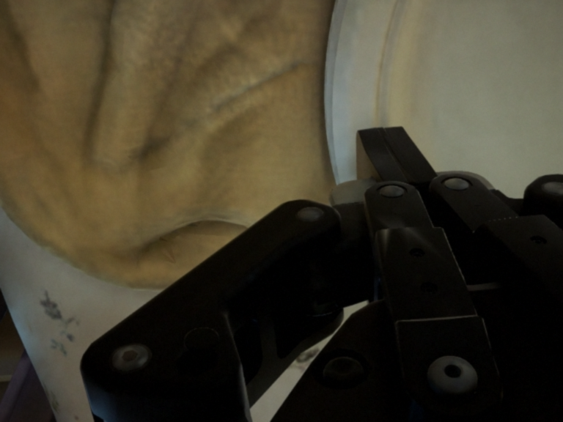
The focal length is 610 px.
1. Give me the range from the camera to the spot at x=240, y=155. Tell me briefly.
It's roughly 21.5 cm from the lens.
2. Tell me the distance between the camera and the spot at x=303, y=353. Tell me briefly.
About 29.2 cm from the camera.
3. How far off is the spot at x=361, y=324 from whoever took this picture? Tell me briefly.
Roughly 9.4 cm.
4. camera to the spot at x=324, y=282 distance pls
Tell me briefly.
Close to 12.0 cm.
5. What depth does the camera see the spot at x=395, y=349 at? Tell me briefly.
8.5 cm from the camera.
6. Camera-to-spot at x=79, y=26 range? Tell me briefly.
I'd estimate 20.6 cm.
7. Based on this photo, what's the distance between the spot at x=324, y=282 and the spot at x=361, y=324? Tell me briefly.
2.6 cm or so.
